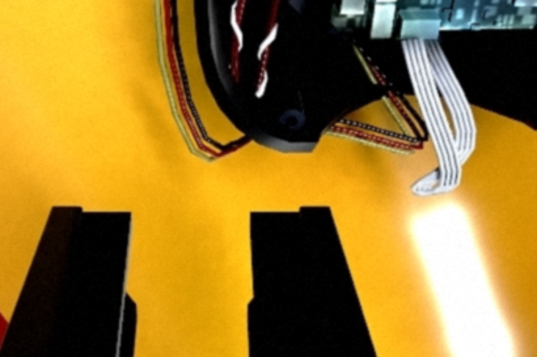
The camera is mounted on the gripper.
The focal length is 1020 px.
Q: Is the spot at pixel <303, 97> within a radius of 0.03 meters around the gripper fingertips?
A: no
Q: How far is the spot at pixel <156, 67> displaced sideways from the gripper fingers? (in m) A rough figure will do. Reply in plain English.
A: The lateral shift required before the jaws line up with the spot at pixel <156, 67> is 0.01 meters to the left.
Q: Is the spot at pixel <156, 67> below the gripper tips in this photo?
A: No.
